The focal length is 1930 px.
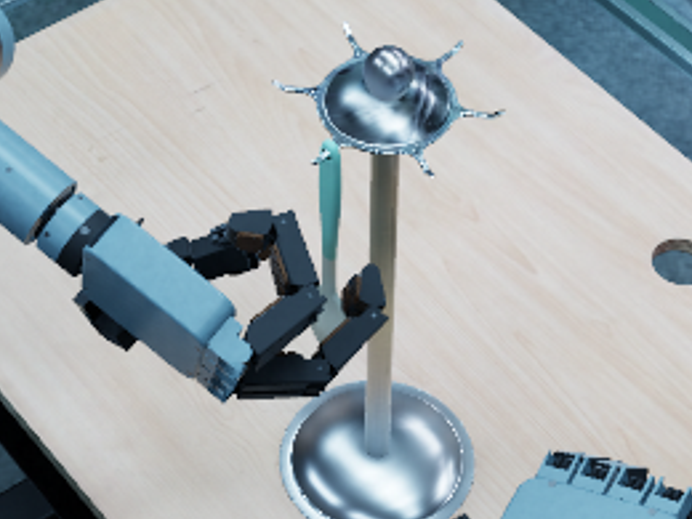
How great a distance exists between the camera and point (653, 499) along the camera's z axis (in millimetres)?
1176

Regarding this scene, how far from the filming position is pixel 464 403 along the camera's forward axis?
1493mm

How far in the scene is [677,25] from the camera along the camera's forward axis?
260.2cm

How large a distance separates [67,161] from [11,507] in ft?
1.948

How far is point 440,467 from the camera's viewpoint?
1.439m

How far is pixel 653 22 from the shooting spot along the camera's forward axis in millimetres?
2605

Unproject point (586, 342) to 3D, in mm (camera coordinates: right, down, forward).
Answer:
(191, 65, 1533)

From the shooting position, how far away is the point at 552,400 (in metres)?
1.496

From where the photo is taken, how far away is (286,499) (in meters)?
1.434

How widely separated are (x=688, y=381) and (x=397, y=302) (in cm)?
23.8

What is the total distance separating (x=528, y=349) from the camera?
1527 mm

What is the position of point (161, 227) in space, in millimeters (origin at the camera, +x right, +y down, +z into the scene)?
(-153, -26, 1599)
